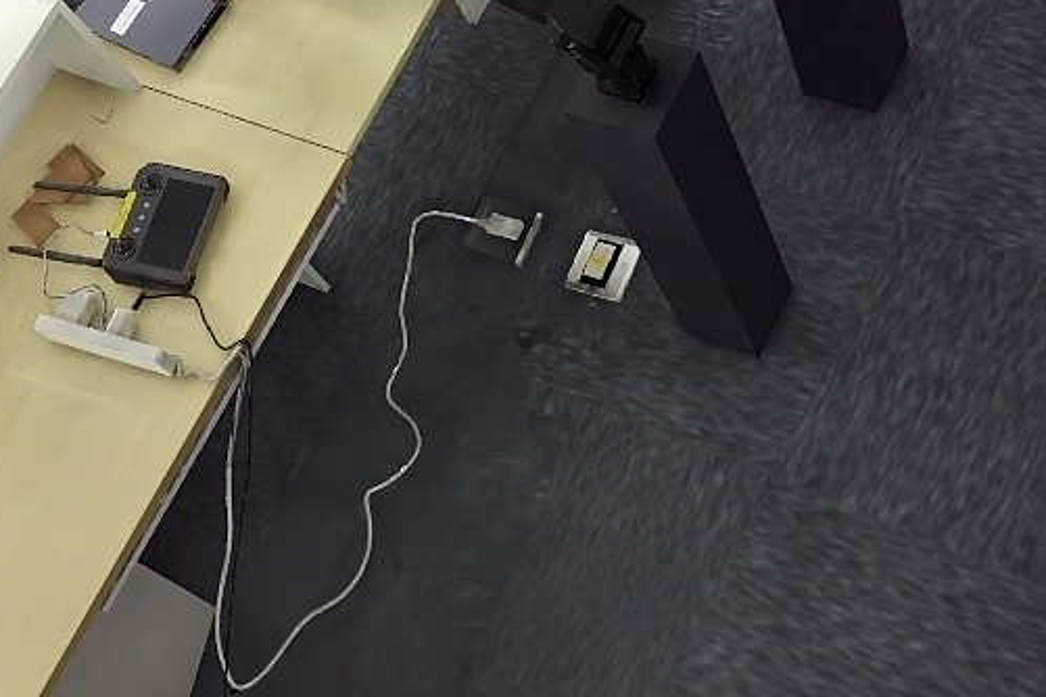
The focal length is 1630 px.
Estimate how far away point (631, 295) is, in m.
2.894
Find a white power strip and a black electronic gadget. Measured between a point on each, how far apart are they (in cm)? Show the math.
White power strip: pixel (111, 343), depth ≈ 228.9 cm
Black electronic gadget: pixel (165, 222), depth ≈ 235.5 cm
Difference across the image ≈ 18.4 cm
Depth difference = 235.5 - 228.9 = 6.6 cm
Total distance = √(difference across the image² + depth difference²) = √(18.4² + 6.6²) = 19.5 cm
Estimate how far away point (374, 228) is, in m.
3.178
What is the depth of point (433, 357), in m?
2.995
